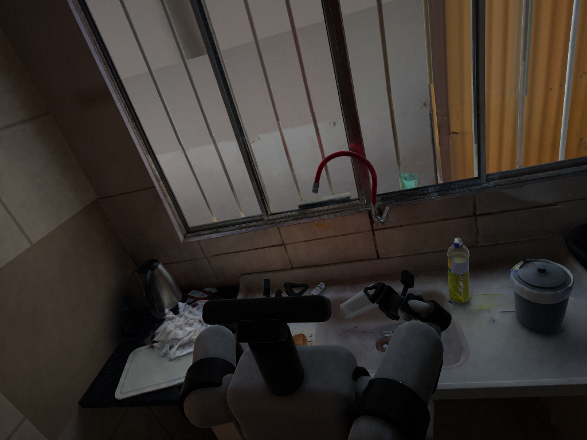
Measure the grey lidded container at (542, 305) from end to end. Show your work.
Physical span ≈ 20.3 cm
Edges: (528, 329), (546, 259)
Span in pixels = √((546 - 528)² + (329 - 259)²) = 72 px
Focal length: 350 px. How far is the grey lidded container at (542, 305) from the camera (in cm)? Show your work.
Depth = focal length · physical span / span in pixels = 350 · 20.3 / 72 = 98.7 cm
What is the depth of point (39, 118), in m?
1.172
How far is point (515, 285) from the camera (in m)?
0.950
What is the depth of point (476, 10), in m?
0.930
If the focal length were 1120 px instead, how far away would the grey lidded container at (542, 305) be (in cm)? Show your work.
Depth = focal length · physical span / span in pixels = 1120 · 20.3 / 72 = 315.8 cm
